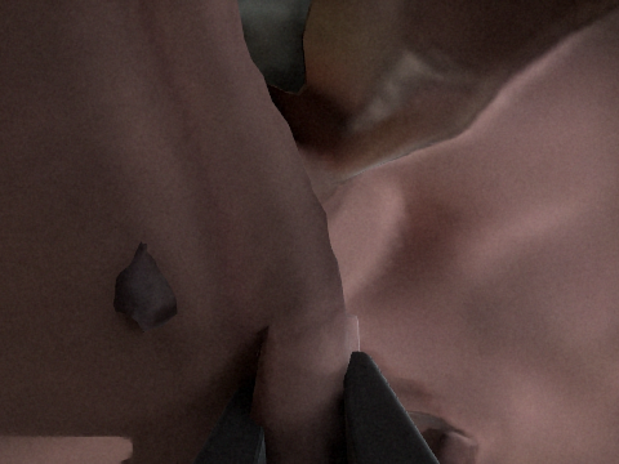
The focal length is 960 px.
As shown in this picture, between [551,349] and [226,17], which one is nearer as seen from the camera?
[226,17]

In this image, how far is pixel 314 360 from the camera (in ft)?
0.324

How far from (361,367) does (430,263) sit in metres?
0.053

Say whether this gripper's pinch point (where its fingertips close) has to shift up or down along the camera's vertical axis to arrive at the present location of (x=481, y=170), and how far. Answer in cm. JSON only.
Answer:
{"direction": "up", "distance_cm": 2.9}

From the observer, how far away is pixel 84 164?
86mm

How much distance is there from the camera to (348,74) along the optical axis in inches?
4.54

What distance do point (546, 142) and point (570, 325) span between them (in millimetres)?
41

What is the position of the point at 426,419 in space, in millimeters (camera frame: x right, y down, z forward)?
(21, 34, 172)

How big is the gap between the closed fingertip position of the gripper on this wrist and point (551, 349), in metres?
0.055

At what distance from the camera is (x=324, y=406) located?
9.9 cm

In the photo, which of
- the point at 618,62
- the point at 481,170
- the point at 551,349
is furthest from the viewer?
the point at 551,349

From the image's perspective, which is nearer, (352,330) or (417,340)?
(352,330)

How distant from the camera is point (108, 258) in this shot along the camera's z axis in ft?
0.303

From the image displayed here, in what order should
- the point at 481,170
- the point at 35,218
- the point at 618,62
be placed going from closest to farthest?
the point at 35,218 → the point at 618,62 → the point at 481,170

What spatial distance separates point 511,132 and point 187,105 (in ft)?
0.157

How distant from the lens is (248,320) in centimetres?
10.0

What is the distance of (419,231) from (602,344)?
34 millimetres

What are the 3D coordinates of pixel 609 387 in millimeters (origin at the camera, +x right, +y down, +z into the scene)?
(51, 26, 161)

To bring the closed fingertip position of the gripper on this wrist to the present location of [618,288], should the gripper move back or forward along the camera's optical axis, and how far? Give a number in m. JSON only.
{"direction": "forward", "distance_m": 0.024}

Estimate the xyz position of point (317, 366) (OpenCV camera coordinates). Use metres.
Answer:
(0.001, 0.014, 0.099)

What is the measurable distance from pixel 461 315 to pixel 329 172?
3.9 centimetres

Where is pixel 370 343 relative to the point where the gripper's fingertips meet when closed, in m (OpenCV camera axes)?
(0.011, -0.001, 0.050)

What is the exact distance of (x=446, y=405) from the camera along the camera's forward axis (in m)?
0.168

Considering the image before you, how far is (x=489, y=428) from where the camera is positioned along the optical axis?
16.9cm

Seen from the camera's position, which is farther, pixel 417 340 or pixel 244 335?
pixel 417 340

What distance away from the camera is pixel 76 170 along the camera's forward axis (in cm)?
8.6
